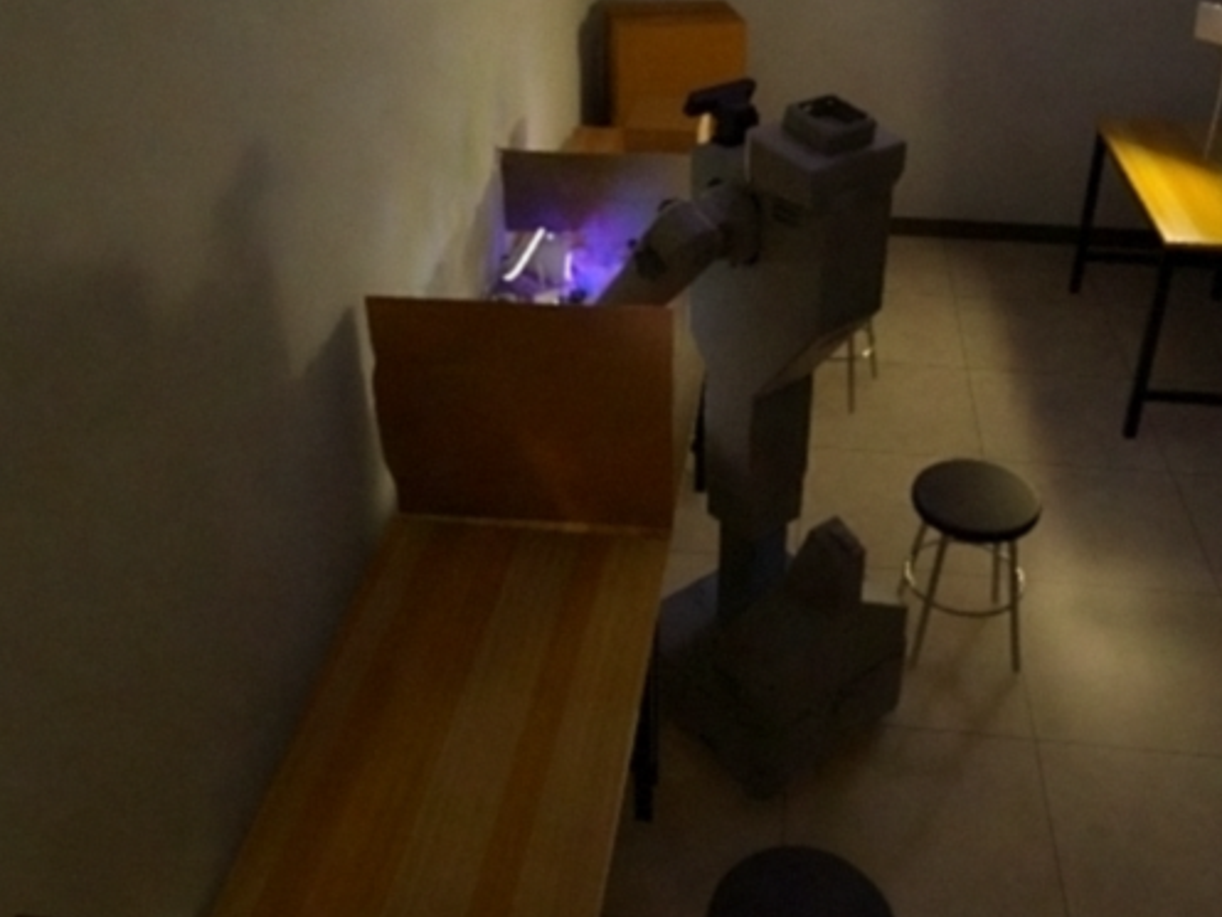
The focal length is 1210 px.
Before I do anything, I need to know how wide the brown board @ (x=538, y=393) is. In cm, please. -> roughly 58 cm
